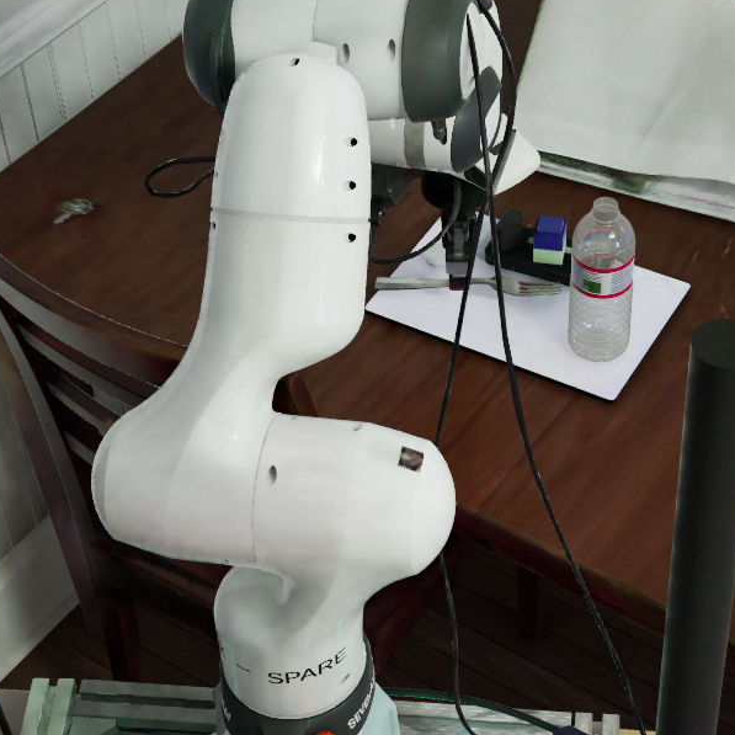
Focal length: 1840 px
Which is the far one, the silver fork at 399,285 or pixel 104,520? Answer: silver fork at 399,285
Range to the water bottle at 596,304, in feet? Leave out the unit. Answer: 6.1
camera to pixel 79,35 distance pls
Use feet. Leave out the unit. Answer: 7.4
Need the camera-distance difference: pixel 580,650 minus pixel 42,385. Use feet. Leave out the unit. Answer: 1.9
